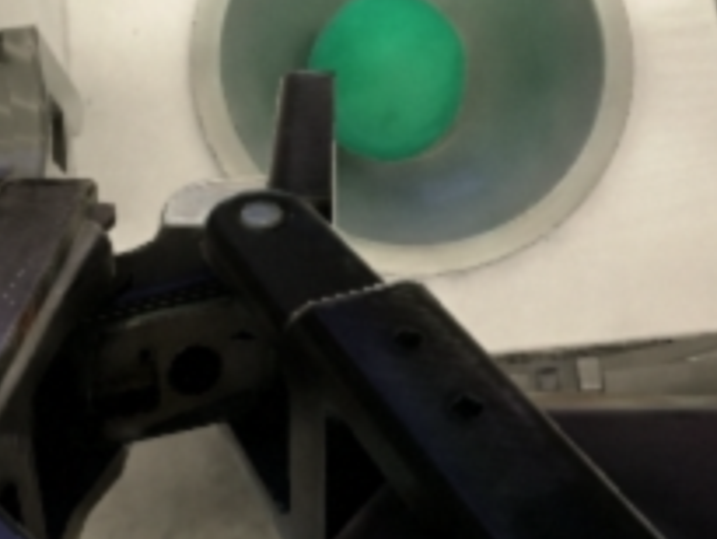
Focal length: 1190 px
**From this vantage point, how far off is the green ball at (382, 57) in meters?**
0.442

**From this vantage point, how far off is point (704, 484) in meters?**
0.092

**From this vantage point, how far off is point (470, 120) in meters?**
0.498

**From this vantage point, how far off is point (243, 92) in meters?**
0.460

**From this vantage point, how far off is point (299, 407) in meters?**
0.104

**From this vantage point, how far off is point (638, 117) in meters?**
0.439

